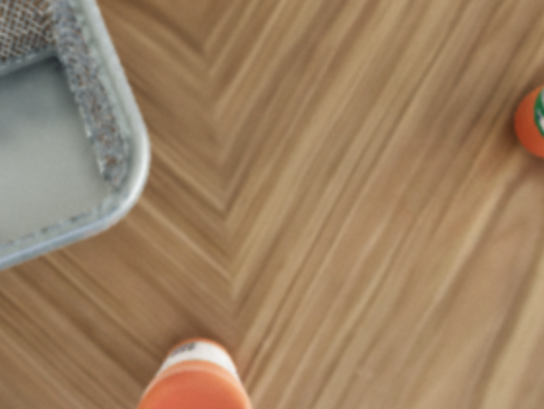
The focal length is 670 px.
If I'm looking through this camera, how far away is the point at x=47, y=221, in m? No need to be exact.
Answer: Close to 0.24 m.
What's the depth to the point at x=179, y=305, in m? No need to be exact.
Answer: Approximately 0.24 m.
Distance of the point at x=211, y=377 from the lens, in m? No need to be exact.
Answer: About 0.14 m.
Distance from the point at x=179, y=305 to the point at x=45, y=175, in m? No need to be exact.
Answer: Approximately 0.07 m.
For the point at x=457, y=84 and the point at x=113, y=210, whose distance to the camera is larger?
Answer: That would be the point at x=457, y=84.
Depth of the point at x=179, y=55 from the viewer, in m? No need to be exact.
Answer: Around 0.26 m.
